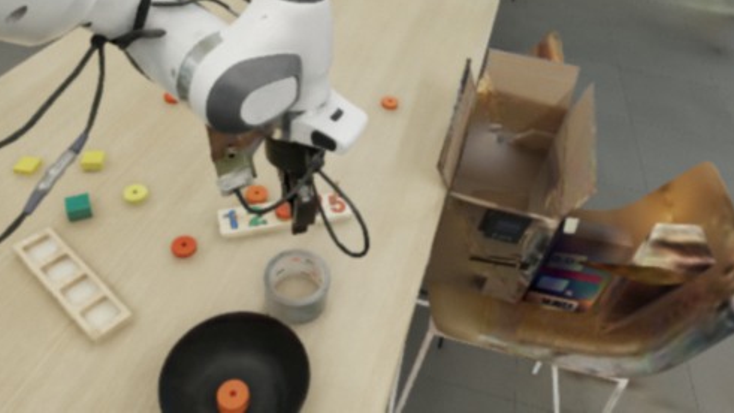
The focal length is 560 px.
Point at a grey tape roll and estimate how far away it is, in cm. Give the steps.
Position in the image: (283, 310)
Edges: (296, 248), (296, 324)
Apparent size = 324 - 248 = 76 px
Real size: about 10.6 cm
Depth = focal length * real size / apparent size = 560 * 10.6 / 76 = 78.1 cm
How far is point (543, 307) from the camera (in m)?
1.171
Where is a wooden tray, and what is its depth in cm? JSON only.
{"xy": [76, 301], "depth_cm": 76.8}
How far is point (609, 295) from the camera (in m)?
1.131
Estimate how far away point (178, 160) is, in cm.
100.4
